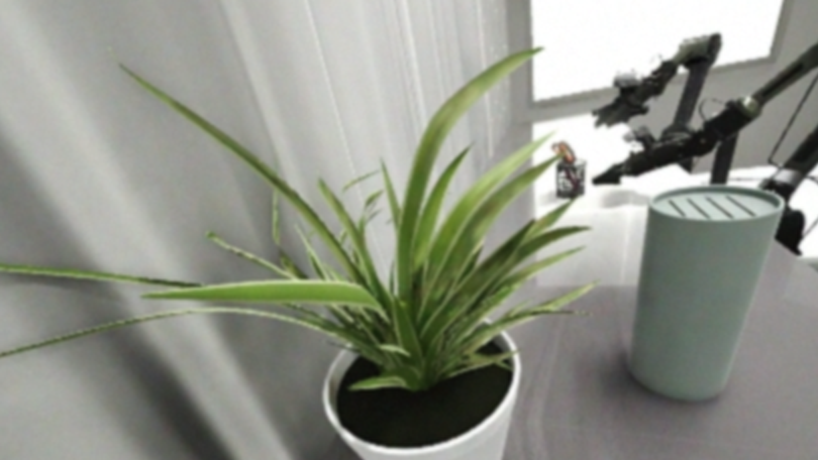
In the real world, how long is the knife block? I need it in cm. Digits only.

23.6

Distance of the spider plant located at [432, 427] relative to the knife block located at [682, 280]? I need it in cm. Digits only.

27.7

